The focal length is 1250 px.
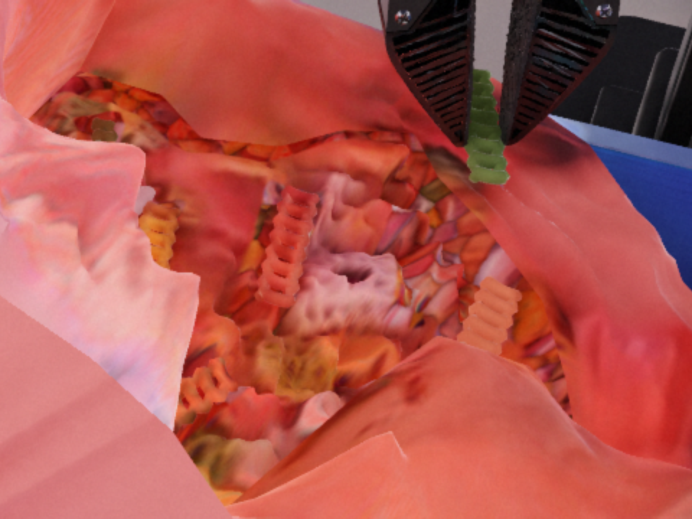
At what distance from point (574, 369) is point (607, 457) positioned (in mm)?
67

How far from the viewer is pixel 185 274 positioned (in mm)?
288

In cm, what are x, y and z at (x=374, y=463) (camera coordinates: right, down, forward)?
(0.6, 4.7, 28.9)

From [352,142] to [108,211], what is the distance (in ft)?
0.60

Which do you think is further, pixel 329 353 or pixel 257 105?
pixel 257 105

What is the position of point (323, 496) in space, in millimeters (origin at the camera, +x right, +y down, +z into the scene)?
(-5, 55, 290)

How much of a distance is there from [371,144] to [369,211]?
0.03 metres

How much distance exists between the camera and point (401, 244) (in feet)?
1.50

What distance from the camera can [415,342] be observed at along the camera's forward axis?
434 millimetres

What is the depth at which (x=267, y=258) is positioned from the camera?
1.401 ft

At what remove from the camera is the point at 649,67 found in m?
1.12

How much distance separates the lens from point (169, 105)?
1.561ft

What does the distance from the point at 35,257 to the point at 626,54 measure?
3.020 feet

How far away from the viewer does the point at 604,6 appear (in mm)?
368

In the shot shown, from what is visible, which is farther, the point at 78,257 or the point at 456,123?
the point at 456,123

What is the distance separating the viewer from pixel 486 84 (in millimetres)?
421
